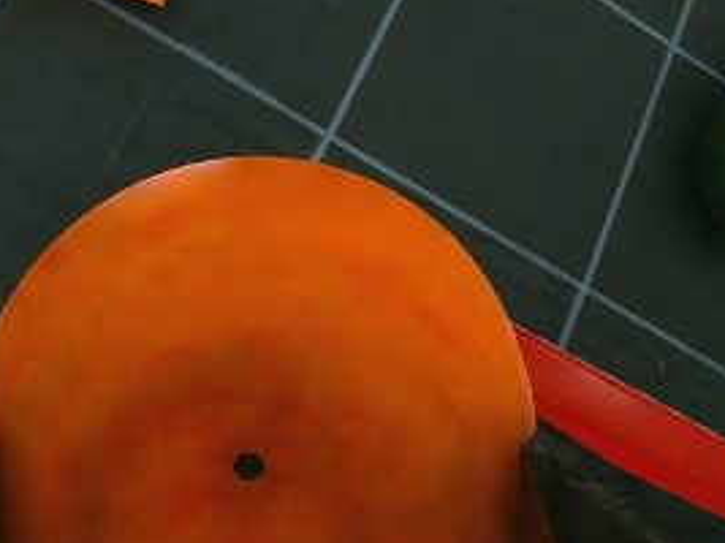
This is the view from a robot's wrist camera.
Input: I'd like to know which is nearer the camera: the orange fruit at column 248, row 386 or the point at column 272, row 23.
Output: It's the orange fruit at column 248, row 386.
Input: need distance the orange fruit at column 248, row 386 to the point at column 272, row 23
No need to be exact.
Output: About 20 centimeters, straight-line.
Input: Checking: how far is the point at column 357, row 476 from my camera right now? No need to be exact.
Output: Around 12 centimeters.
